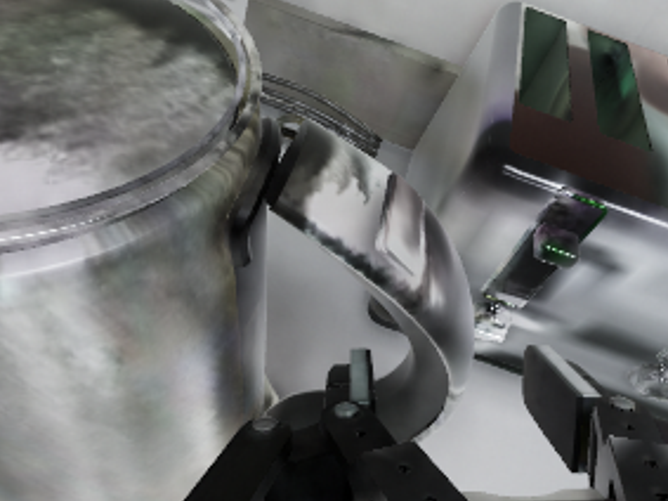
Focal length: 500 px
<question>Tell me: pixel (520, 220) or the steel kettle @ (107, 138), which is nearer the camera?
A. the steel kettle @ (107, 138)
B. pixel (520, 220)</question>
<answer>A</answer>
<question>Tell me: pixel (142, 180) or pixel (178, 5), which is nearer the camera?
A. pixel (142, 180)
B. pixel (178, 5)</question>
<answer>A</answer>
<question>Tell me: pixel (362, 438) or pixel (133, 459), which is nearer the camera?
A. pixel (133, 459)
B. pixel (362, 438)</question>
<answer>B</answer>
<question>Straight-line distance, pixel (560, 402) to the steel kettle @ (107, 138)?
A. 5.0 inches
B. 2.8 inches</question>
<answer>A</answer>
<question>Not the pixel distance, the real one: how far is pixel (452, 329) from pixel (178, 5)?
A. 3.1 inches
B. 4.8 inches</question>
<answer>B</answer>
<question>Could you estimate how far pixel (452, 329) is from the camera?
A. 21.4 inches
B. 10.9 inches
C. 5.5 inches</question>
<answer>C</answer>
